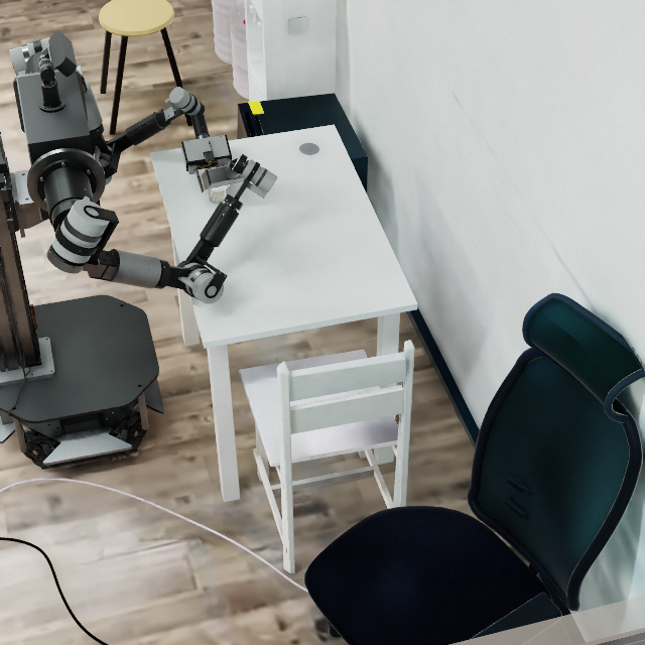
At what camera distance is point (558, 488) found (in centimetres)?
331.8

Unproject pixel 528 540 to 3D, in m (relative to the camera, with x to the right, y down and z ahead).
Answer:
(0.542, 0.573, 3.513)

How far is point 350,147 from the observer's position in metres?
4.756

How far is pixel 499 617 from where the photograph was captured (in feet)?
10.851

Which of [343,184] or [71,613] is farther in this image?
[343,184]

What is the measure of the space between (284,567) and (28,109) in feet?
4.980

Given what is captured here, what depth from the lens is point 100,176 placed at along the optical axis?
11.592 ft

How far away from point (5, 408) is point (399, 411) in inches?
48.80

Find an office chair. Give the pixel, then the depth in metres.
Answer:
[532,497], 3.409 metres

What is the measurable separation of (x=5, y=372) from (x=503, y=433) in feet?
5.259

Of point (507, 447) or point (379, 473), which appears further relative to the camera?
point (379, 473)

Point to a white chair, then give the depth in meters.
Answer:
(300, 409), 3.491 meters

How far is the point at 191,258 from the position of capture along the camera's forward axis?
365.0 cm

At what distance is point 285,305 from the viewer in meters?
3.718

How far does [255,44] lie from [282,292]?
71.31 inches

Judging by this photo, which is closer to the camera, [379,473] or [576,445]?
[576,445]

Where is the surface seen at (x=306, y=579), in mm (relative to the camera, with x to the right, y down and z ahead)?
(-40, 660, 3425)

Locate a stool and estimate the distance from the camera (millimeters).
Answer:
(122, 12), 5476 millimeters

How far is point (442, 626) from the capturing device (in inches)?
129.52

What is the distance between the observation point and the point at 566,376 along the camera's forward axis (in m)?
3.262
